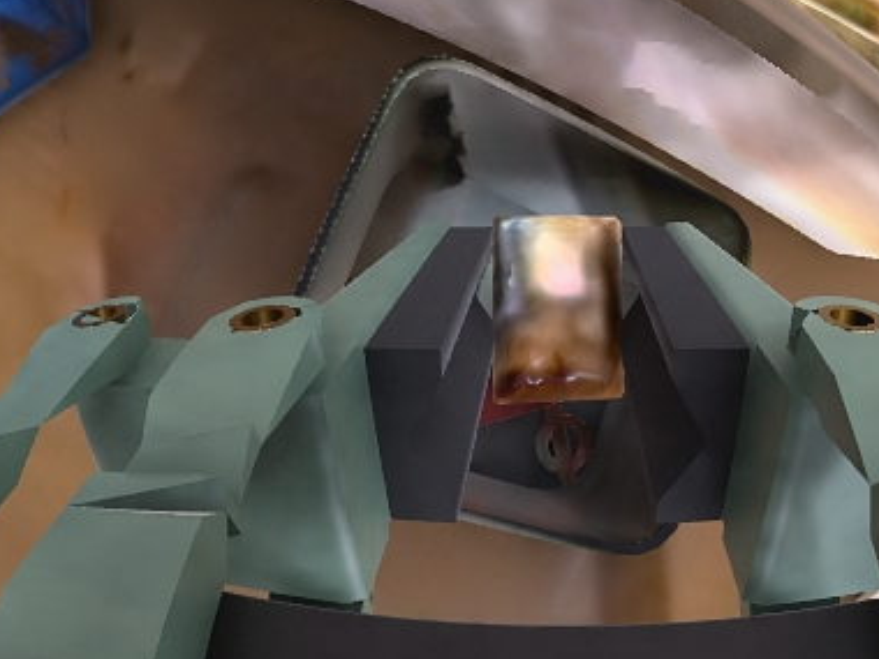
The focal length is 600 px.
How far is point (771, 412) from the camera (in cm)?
4.8
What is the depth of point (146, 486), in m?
0.026
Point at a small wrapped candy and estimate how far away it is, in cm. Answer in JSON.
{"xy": [547, 336], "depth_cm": 10.0}
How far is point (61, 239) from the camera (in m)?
0.119
